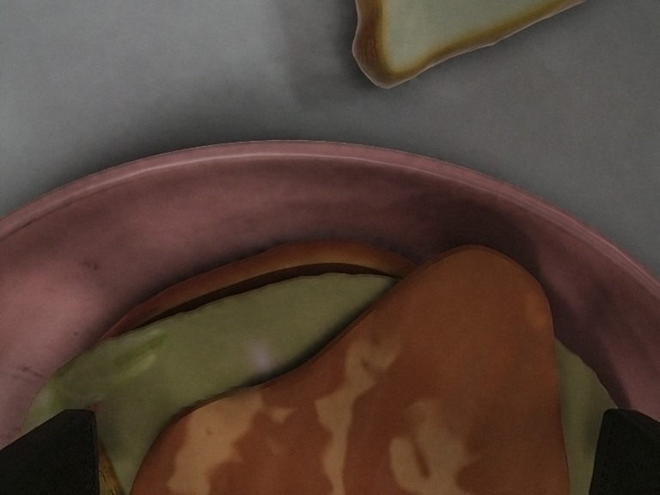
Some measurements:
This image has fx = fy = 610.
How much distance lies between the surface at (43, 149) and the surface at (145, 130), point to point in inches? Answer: Around 1.0 inches
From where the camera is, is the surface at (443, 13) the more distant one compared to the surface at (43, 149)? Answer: No
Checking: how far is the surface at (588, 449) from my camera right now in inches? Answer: Around 5.2 inches
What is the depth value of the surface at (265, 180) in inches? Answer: Around 5.1 inches
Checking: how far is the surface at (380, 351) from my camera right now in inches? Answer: Around 4.8 inches
